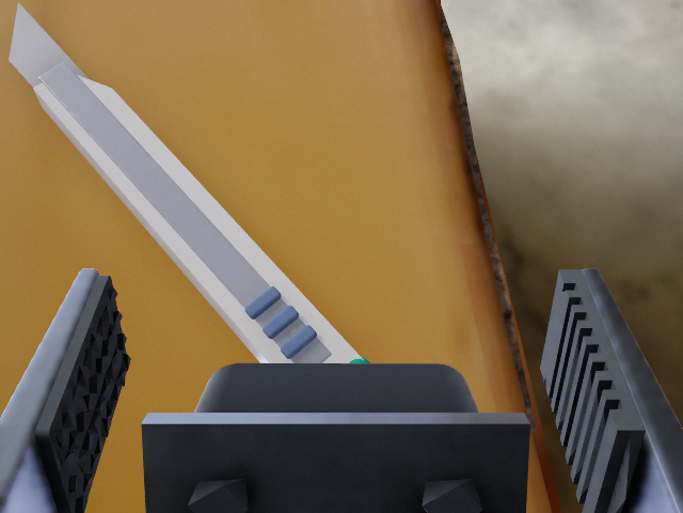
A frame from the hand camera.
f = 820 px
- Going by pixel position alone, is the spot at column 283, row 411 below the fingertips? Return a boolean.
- True.
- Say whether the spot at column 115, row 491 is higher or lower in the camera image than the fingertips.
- Lower.
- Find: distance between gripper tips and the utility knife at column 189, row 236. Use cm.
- 7.8 cm.
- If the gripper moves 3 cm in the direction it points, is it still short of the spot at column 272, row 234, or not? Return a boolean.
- True
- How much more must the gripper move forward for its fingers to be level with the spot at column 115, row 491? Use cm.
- 1.3 cm.
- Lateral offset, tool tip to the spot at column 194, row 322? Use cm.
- 3.9 cm left.
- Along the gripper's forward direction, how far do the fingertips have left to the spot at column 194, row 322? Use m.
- 0.051 m.
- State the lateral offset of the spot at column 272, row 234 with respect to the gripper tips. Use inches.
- 0.8 in left.
